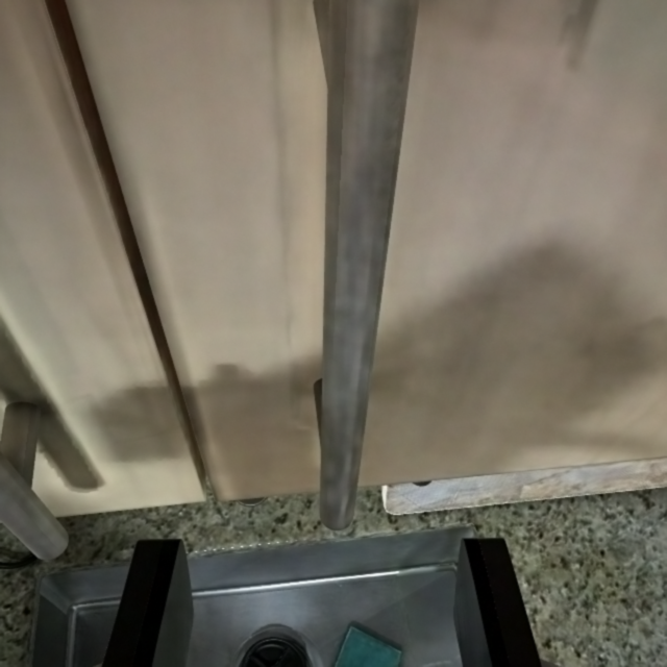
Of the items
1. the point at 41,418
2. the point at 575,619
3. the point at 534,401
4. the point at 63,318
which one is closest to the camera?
the point at 63,318

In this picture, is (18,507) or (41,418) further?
(41,418)

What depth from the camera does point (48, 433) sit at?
234 mm

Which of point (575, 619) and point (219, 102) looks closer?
point (219, 102)

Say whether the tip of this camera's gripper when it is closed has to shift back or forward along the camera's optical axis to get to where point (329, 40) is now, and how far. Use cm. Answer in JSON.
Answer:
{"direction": "back", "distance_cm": 4.3}

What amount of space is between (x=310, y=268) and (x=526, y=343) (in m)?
0.078

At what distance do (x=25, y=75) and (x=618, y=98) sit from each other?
11.2 centimetres

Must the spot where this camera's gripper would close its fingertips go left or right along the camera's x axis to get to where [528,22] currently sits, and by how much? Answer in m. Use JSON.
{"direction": "right", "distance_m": 0.036}

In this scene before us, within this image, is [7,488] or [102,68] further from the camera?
[7,488]

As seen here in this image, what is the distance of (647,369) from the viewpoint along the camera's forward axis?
0.802ft

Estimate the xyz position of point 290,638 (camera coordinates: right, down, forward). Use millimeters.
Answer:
(-57, 402, 976)

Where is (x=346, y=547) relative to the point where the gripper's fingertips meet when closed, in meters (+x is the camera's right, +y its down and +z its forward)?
(0.018, 0.225, 0.791)

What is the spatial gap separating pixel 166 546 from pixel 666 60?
12.9cm

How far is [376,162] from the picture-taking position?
10.9cm

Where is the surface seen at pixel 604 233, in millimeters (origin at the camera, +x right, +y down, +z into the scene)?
(67, -25, 183)

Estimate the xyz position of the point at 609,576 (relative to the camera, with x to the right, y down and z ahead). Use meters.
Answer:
(0.324, 0.286, 0.870)

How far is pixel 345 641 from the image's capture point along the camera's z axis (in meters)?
0.954

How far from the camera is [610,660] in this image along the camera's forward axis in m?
0.819

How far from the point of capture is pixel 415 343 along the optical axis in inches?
8.46

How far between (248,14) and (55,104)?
0.129 ft

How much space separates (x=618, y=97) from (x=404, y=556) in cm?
90.4

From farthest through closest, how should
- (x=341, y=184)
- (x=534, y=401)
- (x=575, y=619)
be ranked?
(x=575, y=619) → (x=534, y=401) → (x=341, y=184)

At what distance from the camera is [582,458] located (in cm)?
30.2

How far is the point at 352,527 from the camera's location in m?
0.896

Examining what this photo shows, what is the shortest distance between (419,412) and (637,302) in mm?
79

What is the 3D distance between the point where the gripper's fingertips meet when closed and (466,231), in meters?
0.084

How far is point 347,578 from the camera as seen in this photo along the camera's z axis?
1.011 metres
